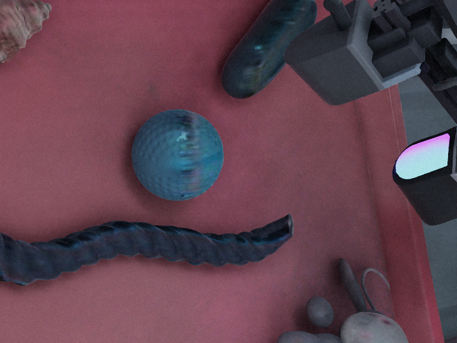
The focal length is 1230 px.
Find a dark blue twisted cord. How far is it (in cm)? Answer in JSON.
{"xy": [82, 245], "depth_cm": 52.7}
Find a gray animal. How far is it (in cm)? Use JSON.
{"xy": [378, 324], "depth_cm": 59.2}
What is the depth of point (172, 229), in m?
0.558
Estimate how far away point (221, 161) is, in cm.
55.2
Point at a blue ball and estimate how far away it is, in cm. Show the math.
Pixel: (172, 159)
Edge pixels: (131, 154), (223, 154)
Apparent size = 223 - 131 = 92 px
Actual size ≈ 4.1 cm
Depth = focal length · actual size / apparent size = 1230 · 4.1 / 92 = 54.8 cm
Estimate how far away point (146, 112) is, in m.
0.574
